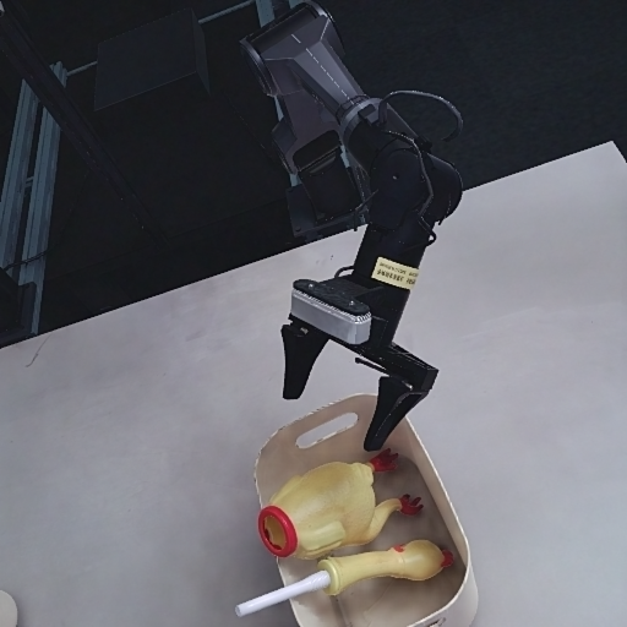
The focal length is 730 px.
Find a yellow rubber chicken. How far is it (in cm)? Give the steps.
Pixel: (319, 529)
Endpoints: (325, 464), (348, 546)
Span in pixels = √((348 - 325)² + (546 - 464)²) = 85 px
Real span ≈ 8.5 cm
Depth = focal length × real span / span in pixels = 730 × 8.5 / 85 = 73.0 cm
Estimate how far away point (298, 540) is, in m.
0.70
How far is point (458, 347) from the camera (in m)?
0.97
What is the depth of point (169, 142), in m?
1.46
